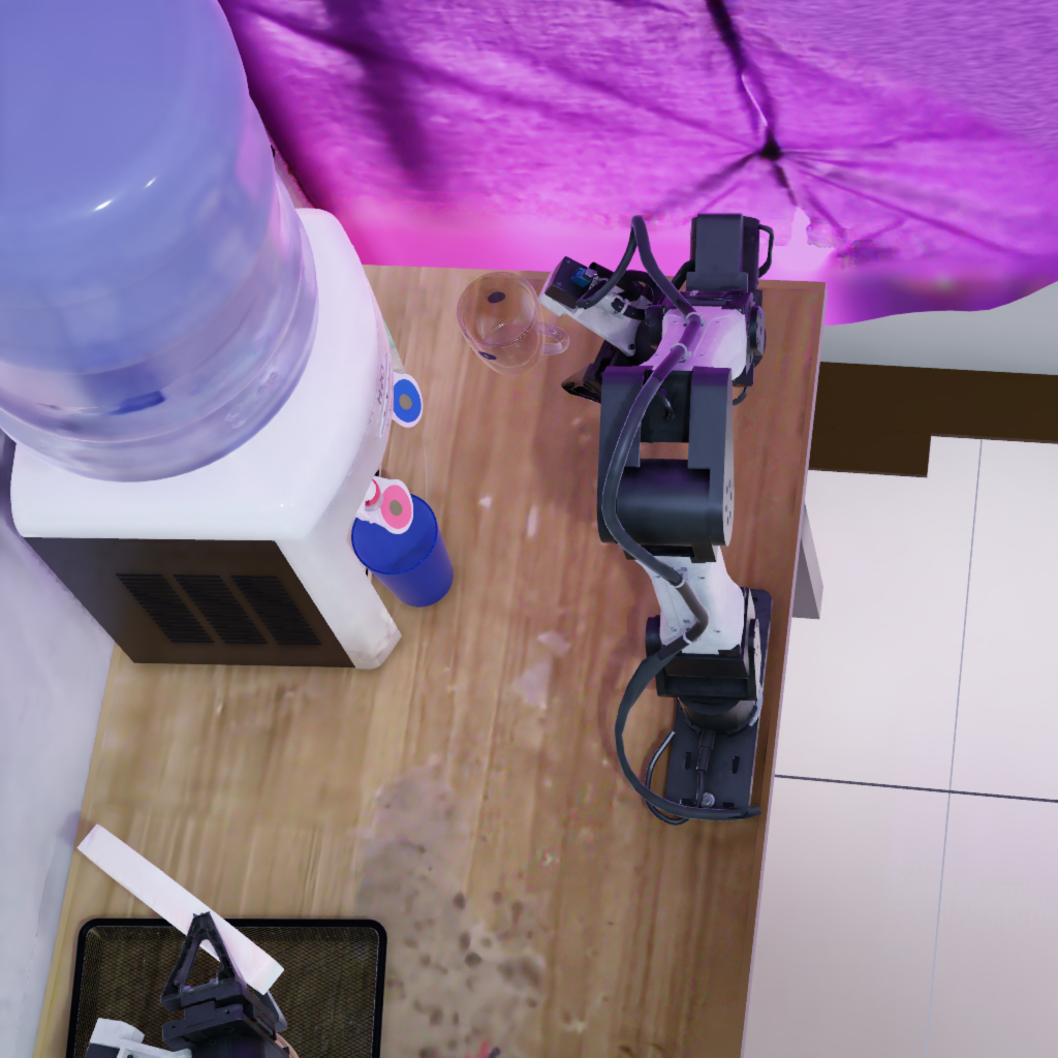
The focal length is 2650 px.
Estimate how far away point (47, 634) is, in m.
2.235
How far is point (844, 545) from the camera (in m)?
3.038
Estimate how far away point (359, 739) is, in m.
2.300
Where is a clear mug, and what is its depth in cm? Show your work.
Pixel: (502, 335)
Endpoints: (474, 280), (536, 364)
Size in the image = sqrt((536 - 474)^2 + (364 - 280)^2) = 104 px
Real size ≈ 9.8 cm
Distance = focal length * real size / size in the image = 2650 * 9.8 / 104 = 249.7 cm
